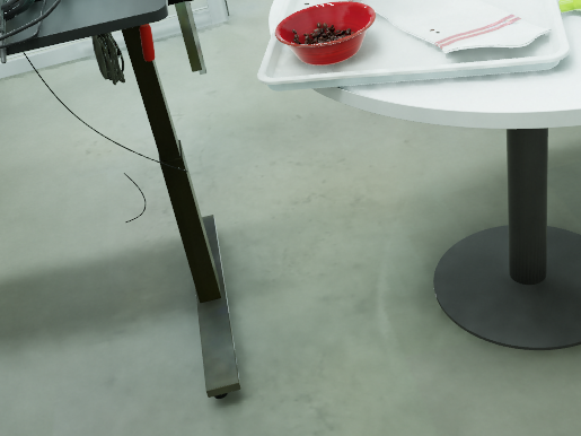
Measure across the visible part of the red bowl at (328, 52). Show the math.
Real size ≈ 14.1 cm
Edges: (279, 41), (369, 26)
Size in the image = √((369 - 279)² + (41 - 26)²) = 91 px
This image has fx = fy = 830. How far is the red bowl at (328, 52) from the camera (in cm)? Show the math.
Depth = focal length · real size / size in the image = 830 · 14.1 / 91 = 128.6 cm
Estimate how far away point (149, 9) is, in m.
1.255
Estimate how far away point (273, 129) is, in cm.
262.8
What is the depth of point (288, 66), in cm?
136.6
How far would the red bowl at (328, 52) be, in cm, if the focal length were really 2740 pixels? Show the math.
Depth = focal length · real size / size in the image = 2740 · 14.1 / 91 = 424.5 cm
